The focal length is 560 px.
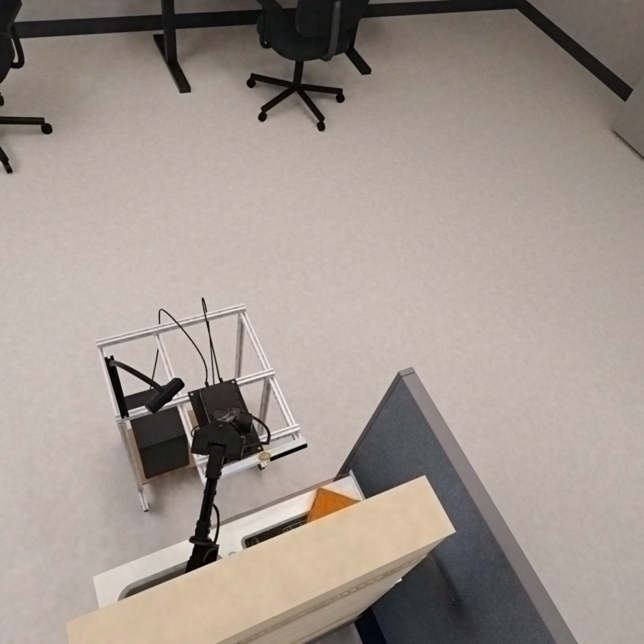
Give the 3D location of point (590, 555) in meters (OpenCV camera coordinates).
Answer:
(1.031, 0.896, 2.151)

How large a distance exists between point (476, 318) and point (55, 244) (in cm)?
205.9

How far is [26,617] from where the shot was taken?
175.2 centimetres

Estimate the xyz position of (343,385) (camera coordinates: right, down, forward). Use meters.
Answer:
(0.095, 0.274, 2.431)

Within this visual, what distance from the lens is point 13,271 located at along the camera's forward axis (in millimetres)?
2515

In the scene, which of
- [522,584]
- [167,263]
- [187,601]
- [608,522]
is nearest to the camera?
[187,601]

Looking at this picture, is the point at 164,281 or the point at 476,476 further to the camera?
the point at 164,281

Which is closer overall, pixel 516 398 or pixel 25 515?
pixel 25 515

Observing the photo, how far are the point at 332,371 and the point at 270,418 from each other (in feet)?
1.175

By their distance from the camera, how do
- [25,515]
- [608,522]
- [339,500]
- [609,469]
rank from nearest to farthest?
[339,500] → [25,515] → [608,522] → [609,469]

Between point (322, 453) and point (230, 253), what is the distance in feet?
3.667

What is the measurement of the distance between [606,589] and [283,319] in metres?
1.672

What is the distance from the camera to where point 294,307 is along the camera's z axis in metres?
2.640

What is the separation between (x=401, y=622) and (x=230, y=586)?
1.049m

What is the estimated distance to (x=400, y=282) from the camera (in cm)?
284.1

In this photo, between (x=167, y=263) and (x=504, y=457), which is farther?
(x=167, y=263)

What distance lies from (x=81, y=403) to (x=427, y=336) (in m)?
1.536

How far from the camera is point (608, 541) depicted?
2195 mm

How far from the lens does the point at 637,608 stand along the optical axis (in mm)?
2059

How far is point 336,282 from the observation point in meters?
2.776

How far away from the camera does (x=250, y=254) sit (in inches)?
110.03

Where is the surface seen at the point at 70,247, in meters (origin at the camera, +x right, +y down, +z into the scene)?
(-1.190, -0.351, 2.645)

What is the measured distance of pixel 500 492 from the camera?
224.6 centimetres
